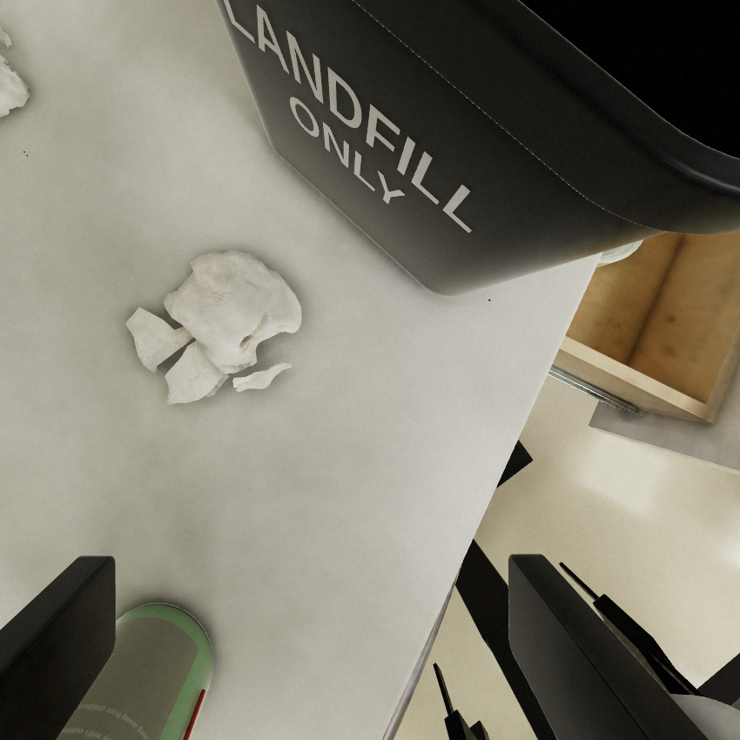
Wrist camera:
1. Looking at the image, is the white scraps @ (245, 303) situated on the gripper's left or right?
Pretty sure it's left.
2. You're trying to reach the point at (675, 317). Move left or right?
Right.
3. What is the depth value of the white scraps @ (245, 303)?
About 190 millimetres.
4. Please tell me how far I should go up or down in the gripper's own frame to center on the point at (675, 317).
Go 63 millimetres up.
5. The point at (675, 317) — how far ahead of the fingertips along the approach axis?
Looks like 261 millimetres.
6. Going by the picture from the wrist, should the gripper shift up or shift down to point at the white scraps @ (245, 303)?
Move the hand up.
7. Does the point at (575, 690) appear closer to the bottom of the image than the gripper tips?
Yes.
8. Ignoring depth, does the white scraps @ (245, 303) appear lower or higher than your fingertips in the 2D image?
The white scraps @ (245, 303) is higher in the 2D image.
